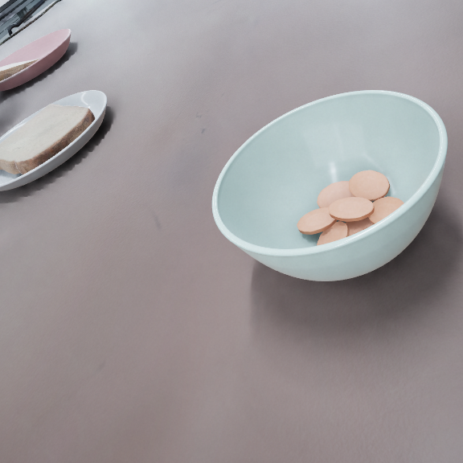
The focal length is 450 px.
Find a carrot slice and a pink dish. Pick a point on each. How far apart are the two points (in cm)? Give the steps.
Carrot slice: at (363, 180), depth ≈ 26.9 cm
Pink dish: at (47, 49), depth ≈ 92.4 cm
Offset in the image plane ≈ 63.8 cm
Depth offset = 92.4 − 26.9 = 65.5 cm
Straight-line distance = √(offset in the image plane² + depth offset²) = √(63.8² + 65.5²) = 91.4 cm
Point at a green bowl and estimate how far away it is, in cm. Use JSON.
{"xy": [380, 130], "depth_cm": 26.2}
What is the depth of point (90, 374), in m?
0.269
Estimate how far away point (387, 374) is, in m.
0.202
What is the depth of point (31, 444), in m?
0.250
